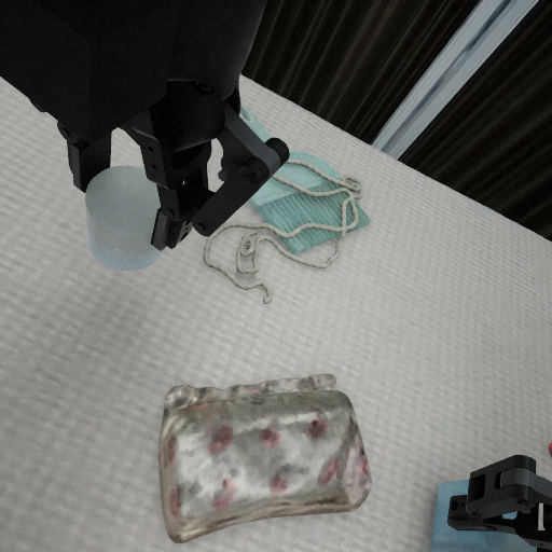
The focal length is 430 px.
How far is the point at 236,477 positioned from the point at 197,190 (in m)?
0.184

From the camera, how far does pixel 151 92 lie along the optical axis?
102 mm

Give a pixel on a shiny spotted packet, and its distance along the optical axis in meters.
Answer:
[271,442], 0.298 meters

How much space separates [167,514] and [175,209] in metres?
0.200

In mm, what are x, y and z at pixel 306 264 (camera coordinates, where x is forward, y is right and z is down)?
(425, 30, -11)

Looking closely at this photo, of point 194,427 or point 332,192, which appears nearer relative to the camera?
point 194,427

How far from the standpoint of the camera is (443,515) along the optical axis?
33.4 centimetres

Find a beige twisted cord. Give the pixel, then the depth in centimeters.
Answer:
[355, 187], 48.4 centimeters

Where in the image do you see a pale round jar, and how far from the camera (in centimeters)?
[106,253], 26.1 centimeters

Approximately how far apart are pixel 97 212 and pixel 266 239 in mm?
201

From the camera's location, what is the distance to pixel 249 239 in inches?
16.02

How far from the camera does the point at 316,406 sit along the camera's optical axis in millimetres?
332

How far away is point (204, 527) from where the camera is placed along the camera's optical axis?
28.3 centimetres

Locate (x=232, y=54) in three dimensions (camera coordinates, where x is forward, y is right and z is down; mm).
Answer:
(146, -15, -74)

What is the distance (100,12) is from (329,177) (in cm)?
40.1

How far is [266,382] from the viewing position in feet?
1.152

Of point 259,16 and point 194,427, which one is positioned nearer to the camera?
point 259,16

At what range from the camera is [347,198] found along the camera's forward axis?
1.509 feet

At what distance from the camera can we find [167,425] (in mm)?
305

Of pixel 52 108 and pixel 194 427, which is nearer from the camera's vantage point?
pixel 52 108
